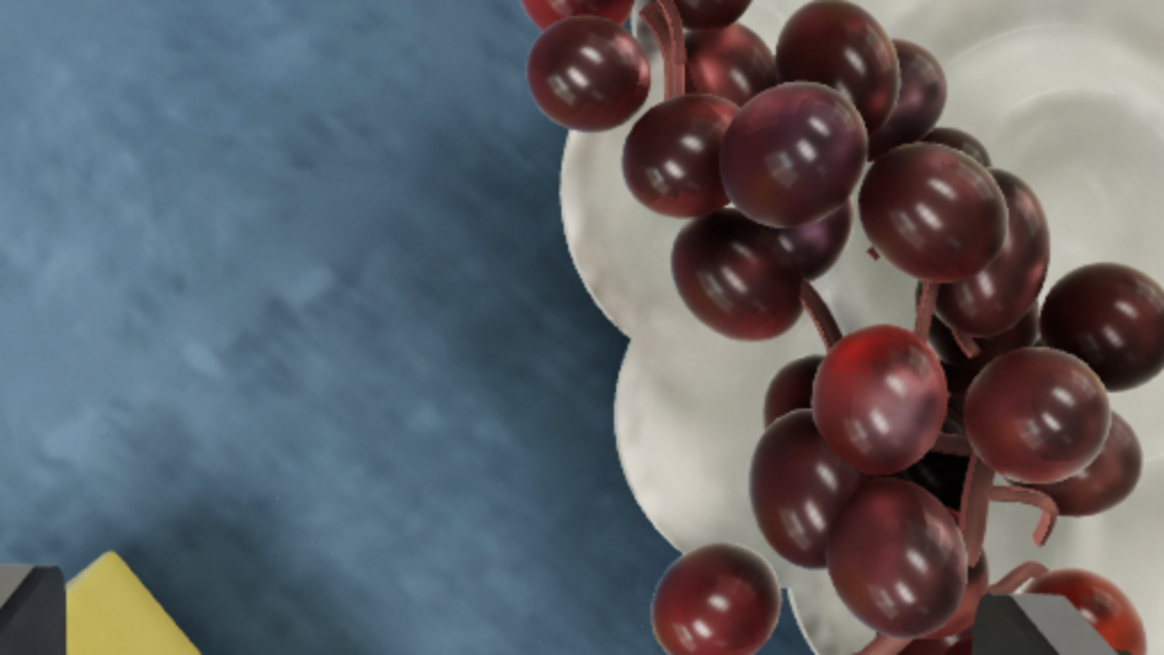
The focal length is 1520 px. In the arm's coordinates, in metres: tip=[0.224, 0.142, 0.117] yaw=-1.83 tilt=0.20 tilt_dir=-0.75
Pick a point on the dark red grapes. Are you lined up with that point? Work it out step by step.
Dark red grapes: pixel (907, 459)
Spot straight below the gripper: (444, 464)
Gap right in the picture ~ 0.060 m
Gap up in the picture ~ 0.011 m
Picture right, in the arm's axes = (cos(yaw), sin(yaw)) = (cos(-1.83), sin(-1.83)) = (-0.256, -0.967)
Picture up, in the arm's axes = (-sin(yaw), cos(yaw)) = (0.967, -0.256)
Move = gap right * picture right + gap up * picture up = 0.060 * (-0.256, -0.967) + 0.011 * (0.967, -0.256) = (-0.005, -0.061) m
Goal = tip + move = (0.224, 0.142) + (-0.005, -0.061) = (0.219, 0.081) m
Length of the move = sqrt((-0.005)**2 + (-0.061)**2) = 0.061 m
Lined up (within 0.02 m)? 0.061 >= 0.02, so no
